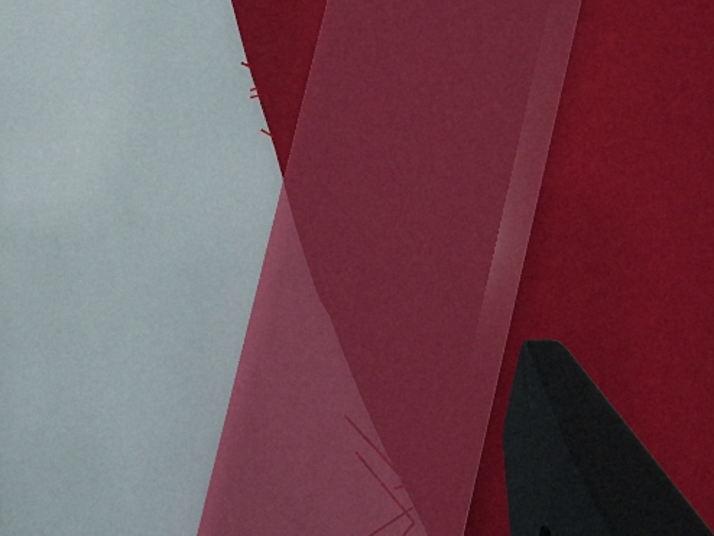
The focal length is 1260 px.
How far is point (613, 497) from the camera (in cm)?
8.4
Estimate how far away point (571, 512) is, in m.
0.090
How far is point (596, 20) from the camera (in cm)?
17.7
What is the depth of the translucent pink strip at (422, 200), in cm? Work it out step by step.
Real size ≈ 3.4 cm
Endpoints: (286, 170), (531, 224)
Size in pixels = √((531 − 286)² + (224 − 170)²) = 251 px
Depth = focal length × real size / size in pixels = 1260 × 3.4 / 251 = 17.1 cm
